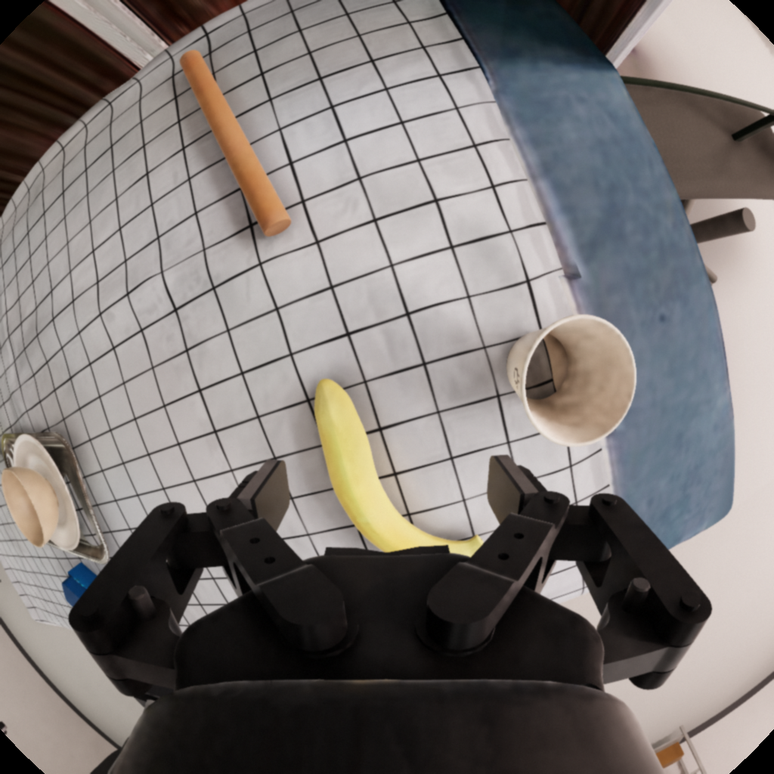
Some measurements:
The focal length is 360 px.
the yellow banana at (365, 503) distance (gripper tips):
11.7 cm.
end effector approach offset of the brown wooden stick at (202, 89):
12.0 cm.
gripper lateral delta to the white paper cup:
Right: 14.0 cm.
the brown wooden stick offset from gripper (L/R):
Left: 16.7 cm.
